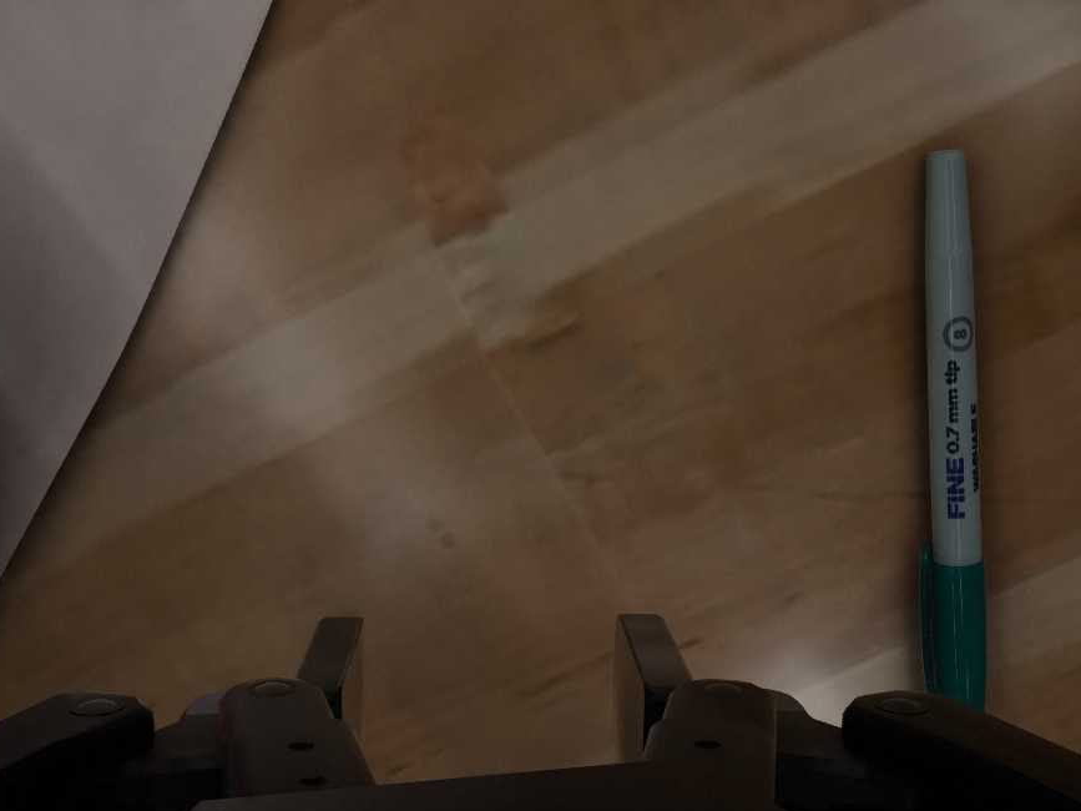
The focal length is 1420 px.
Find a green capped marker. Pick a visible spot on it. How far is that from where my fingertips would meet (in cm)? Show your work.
Where the fingertips would meet: pixel (490, 683), depth ~ 20.5 cm
Green capped marker: pixel (941, 290), depth ~ 30.9 cm
Forward = object depth - fingertip depth = 30.9 - 20.5 = 10.4 cm
Right of the fingertips ~ 10.0 cm
Down from the fingertips ~ -7.1 cm
Distance = sqrt(forward**2 + right**2 + down**2) = sqrt(10.4**2 + 10.0**2 + (-7.1)**2) = 16.1 cm
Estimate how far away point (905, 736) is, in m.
0.145
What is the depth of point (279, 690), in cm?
15.7
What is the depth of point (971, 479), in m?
0.318
